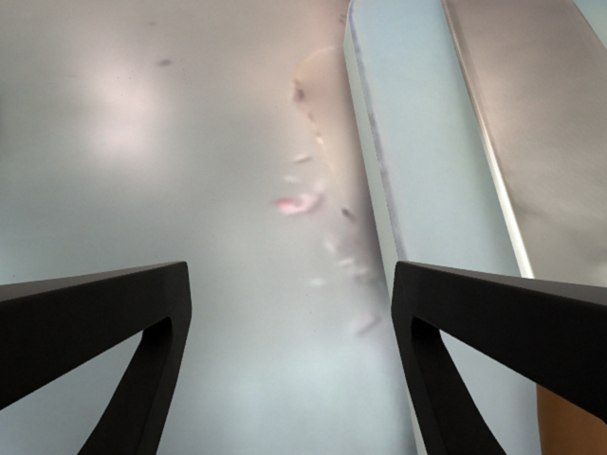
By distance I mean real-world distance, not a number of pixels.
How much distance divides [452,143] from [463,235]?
53 mm

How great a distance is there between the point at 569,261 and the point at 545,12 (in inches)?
7.20

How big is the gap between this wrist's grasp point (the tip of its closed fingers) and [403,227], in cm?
9.3

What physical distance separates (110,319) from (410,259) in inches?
5.20

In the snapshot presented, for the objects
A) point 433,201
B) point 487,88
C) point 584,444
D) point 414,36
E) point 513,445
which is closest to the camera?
point 584,444

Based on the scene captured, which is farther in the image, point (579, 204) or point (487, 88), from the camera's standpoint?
point (487, 88)

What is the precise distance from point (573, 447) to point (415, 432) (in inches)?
2.19

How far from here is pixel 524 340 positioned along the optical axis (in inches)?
1.72

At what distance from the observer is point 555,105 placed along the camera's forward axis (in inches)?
7.78

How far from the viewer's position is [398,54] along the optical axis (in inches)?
9.07

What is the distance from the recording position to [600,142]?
0.604 ft

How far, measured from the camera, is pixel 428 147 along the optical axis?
195 millimetres

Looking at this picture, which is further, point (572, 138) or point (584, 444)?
point (572, 138)

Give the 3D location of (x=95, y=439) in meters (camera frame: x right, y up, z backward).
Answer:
(-0.034, -0.034, -0.062)

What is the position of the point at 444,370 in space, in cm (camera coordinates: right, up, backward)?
(2.6, -2.6, -7.3)

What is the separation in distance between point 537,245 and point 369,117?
0.101 m

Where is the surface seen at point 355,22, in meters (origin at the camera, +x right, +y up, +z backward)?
(0.032, 0.129, -0.245)

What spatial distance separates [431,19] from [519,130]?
0.107 m

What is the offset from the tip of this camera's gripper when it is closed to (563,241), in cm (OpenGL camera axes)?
(10.3, 0.9, -6.1)

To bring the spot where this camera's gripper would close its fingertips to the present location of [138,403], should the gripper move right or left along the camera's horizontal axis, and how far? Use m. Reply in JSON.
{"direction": "left", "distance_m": 0.026}

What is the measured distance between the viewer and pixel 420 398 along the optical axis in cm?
7.4

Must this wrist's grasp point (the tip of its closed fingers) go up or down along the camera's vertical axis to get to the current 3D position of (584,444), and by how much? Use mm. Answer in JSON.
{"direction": "down", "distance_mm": 45}

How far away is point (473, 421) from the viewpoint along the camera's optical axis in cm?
6.6

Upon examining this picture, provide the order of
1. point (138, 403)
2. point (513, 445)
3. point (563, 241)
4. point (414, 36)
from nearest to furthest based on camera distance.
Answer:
point (138, 403)
point (513, 445)
point (563, 241)
point (414, 36)

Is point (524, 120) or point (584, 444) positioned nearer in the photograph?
point (584, 444)

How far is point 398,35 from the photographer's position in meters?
0.239

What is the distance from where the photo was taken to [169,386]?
0.075m
